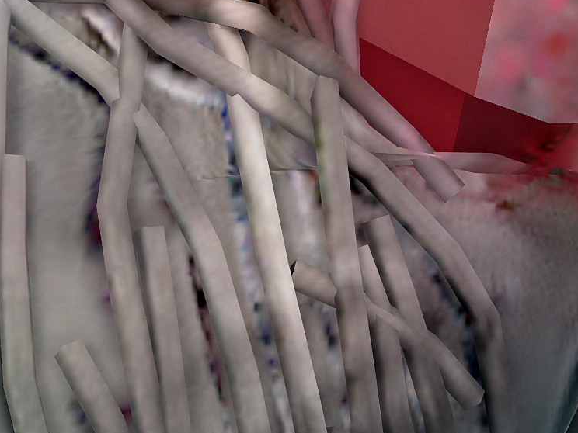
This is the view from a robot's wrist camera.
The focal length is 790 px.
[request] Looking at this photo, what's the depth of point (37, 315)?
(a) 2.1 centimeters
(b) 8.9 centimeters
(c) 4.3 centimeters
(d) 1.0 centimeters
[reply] (b)
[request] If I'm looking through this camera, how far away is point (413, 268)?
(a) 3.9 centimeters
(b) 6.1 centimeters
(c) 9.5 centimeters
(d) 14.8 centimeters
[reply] (c)
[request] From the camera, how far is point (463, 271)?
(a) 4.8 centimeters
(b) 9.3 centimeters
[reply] (b)
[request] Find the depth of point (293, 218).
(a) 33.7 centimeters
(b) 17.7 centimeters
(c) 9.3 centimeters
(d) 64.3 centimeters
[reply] (c)
